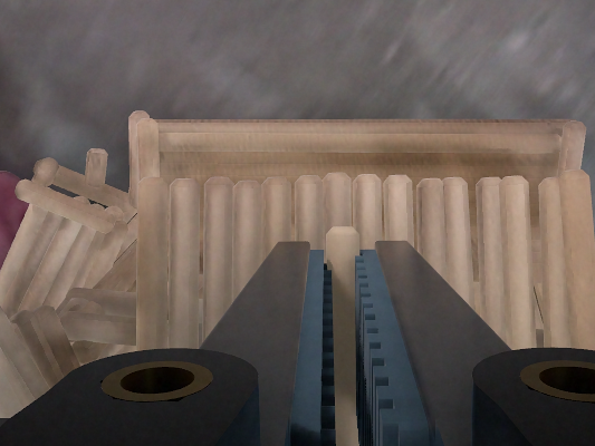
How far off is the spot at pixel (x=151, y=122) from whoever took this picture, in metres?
Roughly 0.169m
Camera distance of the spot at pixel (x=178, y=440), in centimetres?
Roughly 3.5cm
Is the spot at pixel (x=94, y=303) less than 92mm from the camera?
No
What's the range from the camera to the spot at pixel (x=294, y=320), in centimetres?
Roughly 7.2cm
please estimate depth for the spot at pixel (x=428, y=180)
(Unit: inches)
Roughly 4.6in
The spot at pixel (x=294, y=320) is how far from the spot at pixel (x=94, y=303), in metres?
Roughly 0.068m
